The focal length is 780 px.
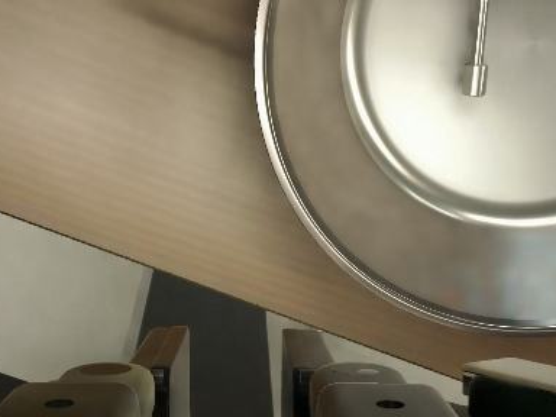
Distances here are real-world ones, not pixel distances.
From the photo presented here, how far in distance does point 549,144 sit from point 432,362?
0.069m

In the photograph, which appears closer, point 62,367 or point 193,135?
point 193,135

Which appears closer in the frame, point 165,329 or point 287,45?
point 165,329

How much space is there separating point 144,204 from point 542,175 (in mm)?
104

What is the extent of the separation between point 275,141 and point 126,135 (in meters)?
0.044

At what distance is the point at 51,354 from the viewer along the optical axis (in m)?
1.012

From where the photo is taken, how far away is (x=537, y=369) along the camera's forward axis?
0.301ft

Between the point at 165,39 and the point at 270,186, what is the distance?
4.6 cm

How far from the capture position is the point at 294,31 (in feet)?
0.564

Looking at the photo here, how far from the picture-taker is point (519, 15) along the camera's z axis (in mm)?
189

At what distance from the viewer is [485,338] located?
8.75 inches

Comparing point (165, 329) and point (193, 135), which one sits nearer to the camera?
point (165, 329)

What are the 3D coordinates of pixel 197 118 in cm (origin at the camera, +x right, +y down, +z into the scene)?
(-2.0, -2.3, 19.5)

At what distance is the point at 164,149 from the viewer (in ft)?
0.648

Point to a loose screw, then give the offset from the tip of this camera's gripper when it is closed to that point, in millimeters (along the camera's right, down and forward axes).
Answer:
(478, 80), offset (56, -64, 47)

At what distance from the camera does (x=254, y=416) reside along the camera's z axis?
39.0 cm

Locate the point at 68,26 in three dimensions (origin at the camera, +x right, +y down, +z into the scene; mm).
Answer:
(-50, -44, 185)

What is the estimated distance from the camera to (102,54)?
0.188 metres
